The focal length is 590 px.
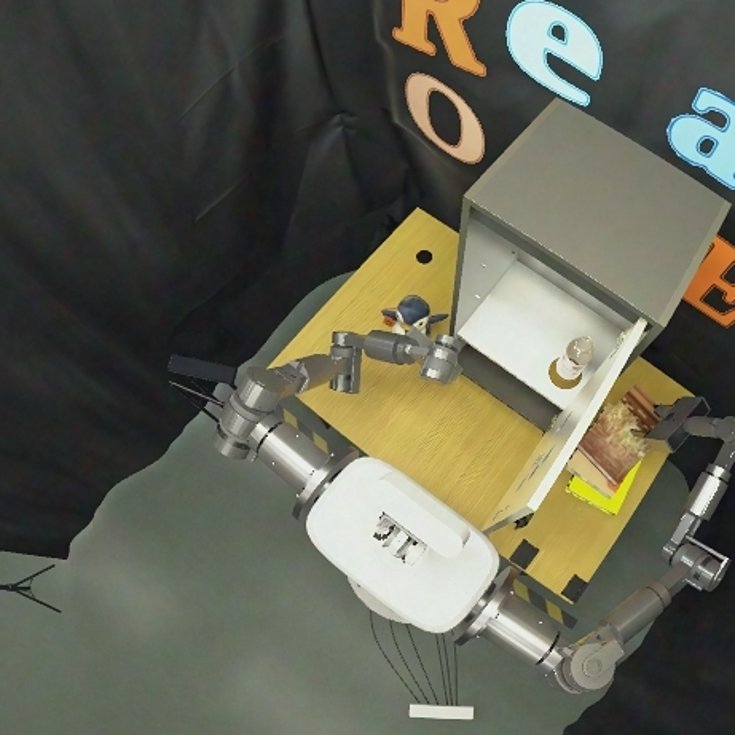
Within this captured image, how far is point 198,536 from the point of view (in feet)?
8.09

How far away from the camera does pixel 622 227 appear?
901 mm

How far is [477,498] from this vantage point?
5.557ft

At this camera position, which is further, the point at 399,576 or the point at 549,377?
the point at 549,377

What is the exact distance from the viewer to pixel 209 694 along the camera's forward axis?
87.59 inches

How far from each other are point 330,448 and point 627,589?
4.695ft

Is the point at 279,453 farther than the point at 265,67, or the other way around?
the point at 265,67

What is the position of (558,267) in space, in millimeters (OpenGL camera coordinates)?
(324, 170, -949)

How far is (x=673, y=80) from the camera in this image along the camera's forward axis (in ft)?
3.15

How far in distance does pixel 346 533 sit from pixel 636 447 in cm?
102.6

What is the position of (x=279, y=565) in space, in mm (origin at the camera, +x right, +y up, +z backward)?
(-384, -843, -2400)

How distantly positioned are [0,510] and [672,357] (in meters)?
2.49

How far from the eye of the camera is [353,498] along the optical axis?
0.97m

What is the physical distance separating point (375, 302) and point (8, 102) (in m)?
1.27

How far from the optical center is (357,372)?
1460 millimetres

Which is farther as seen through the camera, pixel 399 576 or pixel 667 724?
pixel 667 724

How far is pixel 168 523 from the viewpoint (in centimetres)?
249.4
